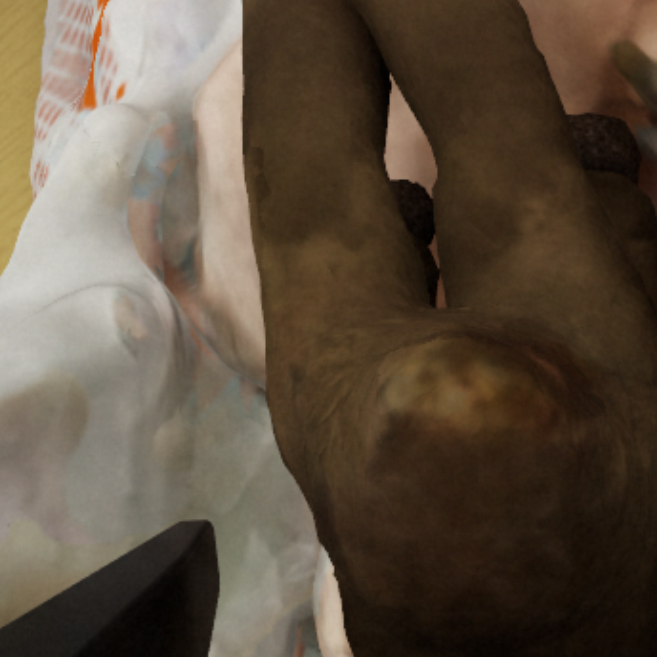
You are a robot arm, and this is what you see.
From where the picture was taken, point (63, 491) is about 14.6 cm away.
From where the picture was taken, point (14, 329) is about 14.9 cm away.
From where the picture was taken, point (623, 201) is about 13.9 cm away.
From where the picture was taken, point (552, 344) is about 8.7 cm away.
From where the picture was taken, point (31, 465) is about 14.2 cm away.
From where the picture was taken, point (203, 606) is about 9.9 cm away.
